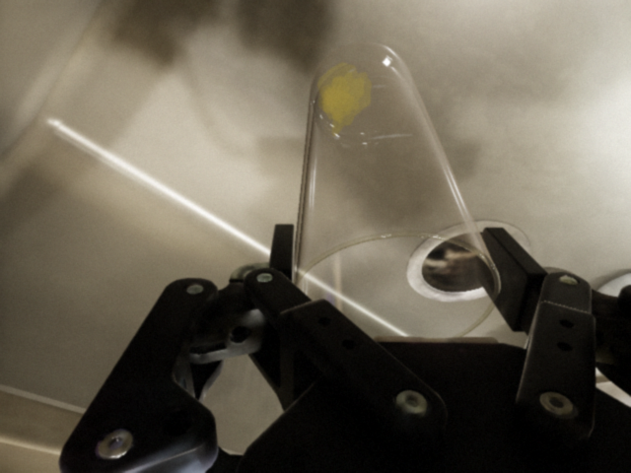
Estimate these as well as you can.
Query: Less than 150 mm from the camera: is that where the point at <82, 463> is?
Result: yep
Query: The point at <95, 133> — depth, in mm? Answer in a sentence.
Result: Relative to the camera, the point at <95, 133> sits at a depth of 296 mm.
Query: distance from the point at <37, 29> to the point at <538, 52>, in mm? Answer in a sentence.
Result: From the point at <37, 29> to the point at <538, 52> it is 266 mm.
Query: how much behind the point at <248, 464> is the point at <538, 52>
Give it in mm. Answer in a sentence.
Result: The depth of the point at <538, 52> exceeds that of the point at <248, 464> by 194 mm.
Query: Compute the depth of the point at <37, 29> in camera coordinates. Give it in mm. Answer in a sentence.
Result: Relative to the camera, the point at <37, 29> sits at a depth of 148 mm.
